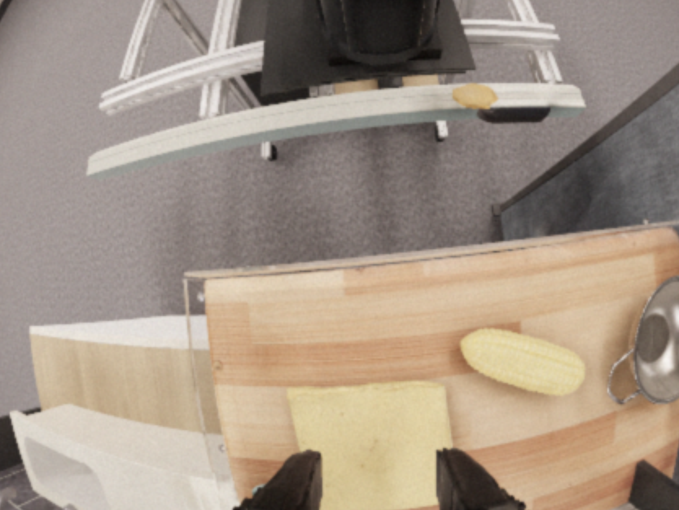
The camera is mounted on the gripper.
**How deep is the silver metal bowl at <653, 357> relative to the fingertips, in the gripper's pointing direction? Use a full sentence.**
Along where the gripper points, the separation between its tips and the silver metal bowl at <653, 357> is 76 mm.

**How far ahead along the tool axis is the yellow corn cob at <539, 372> from the TCP? Use a full sentence.**
For the fingertips to be even with the yellow corn cob at <539, 372>, the arm must advance 51 mm.

**From the hand camera, give the silver metal bowl at <653, 357>'s vertical offset from the gripper centerline. Use a full sentence.**
The TCP, moving up or down in the tool frame to center on the silver metal bowl at <653, 357>, needs to go 10 mm up.

**Distance between end-effector fingertips and the spot at <373, 75>? Use a full sentence.**
The separation between the fingertips and the spot at <373, 75> measures 252 mm.

**How far off is the spot at <648, 100> from the fingertips in each gripper direction? Use a full sentence.**
Using the gripper's own axes, the move from the fingertips to the spot at <648, 100> is 292 mm right, 259 mm up and 102 mm forward.

